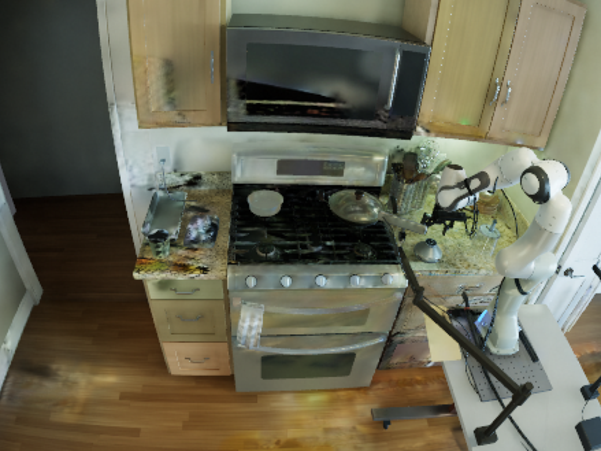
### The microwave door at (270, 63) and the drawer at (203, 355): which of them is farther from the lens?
the drawer

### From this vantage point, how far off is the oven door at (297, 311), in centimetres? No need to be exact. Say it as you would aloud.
one hundred sixty-seven centimetres

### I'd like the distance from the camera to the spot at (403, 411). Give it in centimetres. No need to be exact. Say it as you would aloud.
two hundred eight centimetres

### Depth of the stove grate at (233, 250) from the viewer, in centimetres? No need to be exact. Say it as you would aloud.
one hundred seventy-seven centimetres

